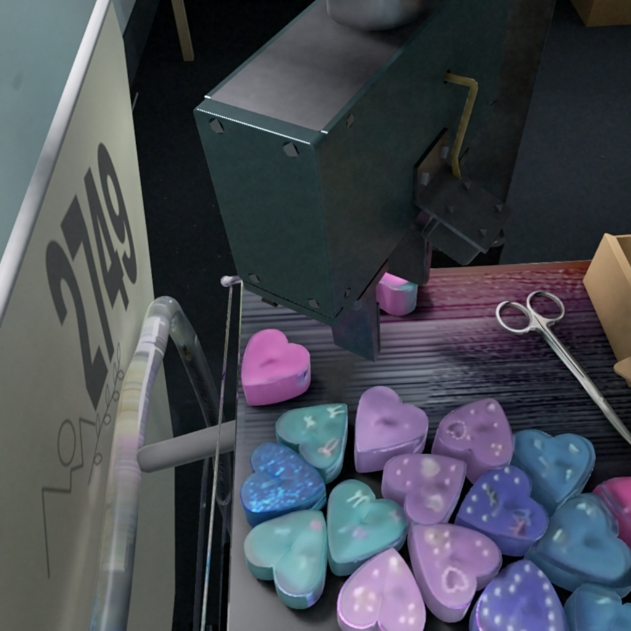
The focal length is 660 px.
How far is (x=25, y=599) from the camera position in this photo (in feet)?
1.09

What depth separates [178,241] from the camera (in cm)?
206.5

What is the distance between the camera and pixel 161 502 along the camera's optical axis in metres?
0.62

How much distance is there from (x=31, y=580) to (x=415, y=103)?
30.0 cm

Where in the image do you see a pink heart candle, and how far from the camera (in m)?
(280,381), 0.370 m

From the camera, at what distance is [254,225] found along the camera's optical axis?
223 millimetres

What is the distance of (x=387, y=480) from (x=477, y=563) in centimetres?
5.7

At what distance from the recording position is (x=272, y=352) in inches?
15.06

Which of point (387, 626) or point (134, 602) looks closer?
point (387, 626)

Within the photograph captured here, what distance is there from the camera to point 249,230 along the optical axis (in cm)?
22.7

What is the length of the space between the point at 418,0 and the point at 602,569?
256mm

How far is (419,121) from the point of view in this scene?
23.8 centimetres

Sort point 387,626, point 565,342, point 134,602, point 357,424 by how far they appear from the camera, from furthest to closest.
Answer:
point 134,602, point 565,342, point 357,424, point 387,626

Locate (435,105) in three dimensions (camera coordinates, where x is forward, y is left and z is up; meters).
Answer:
(0.246, -0.045, 0.079)

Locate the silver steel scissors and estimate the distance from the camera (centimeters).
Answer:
(534,321), 41.3 centimeters

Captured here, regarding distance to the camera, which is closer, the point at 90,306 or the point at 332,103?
the point at 332,103

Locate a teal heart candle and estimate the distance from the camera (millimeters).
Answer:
(354, 540), 317 millimeters

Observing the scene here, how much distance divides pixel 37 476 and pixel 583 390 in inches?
12.24

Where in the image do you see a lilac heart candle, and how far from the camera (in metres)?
(454, 570), 0.303 metres

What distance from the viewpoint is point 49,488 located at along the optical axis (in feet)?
1.21

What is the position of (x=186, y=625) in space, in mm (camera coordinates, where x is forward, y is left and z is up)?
(1354, 266, -638)
